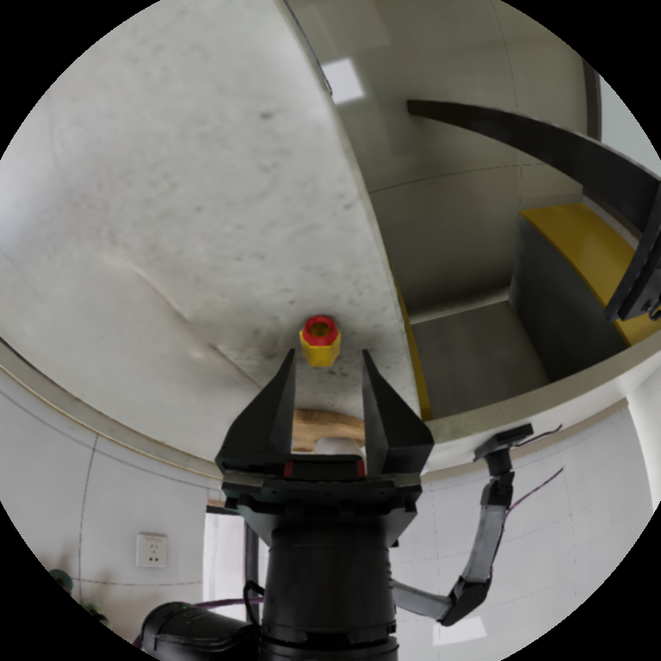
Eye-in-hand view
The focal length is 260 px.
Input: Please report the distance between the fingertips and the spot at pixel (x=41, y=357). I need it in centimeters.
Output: 43.6 cm
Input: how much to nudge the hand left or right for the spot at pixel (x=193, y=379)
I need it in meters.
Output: 0.133 m to the left
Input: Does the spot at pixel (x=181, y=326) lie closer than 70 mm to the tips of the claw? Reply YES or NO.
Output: NO
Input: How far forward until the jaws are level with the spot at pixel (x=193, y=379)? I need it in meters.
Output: 0.034 m
